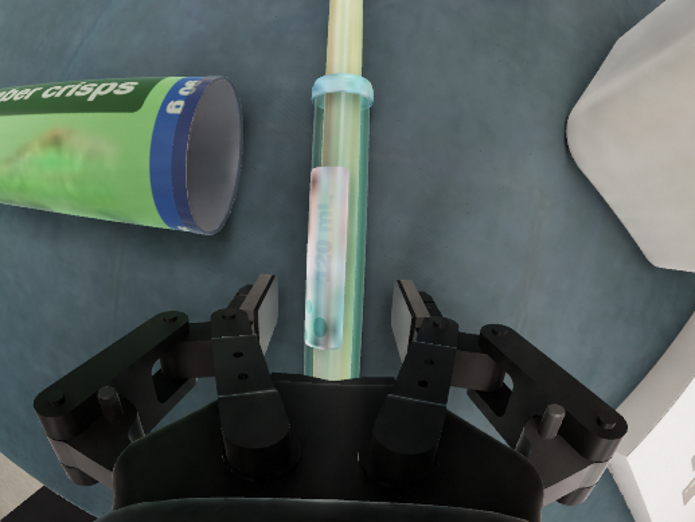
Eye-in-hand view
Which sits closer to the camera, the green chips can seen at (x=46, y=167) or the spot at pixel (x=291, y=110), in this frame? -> The green chips can seen at (x=46, y=167)
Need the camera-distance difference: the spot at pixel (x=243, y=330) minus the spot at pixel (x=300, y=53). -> Approximately -0.070 m
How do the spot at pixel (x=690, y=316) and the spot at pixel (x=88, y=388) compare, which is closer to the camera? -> The spot at pixel (x=88, y=388)
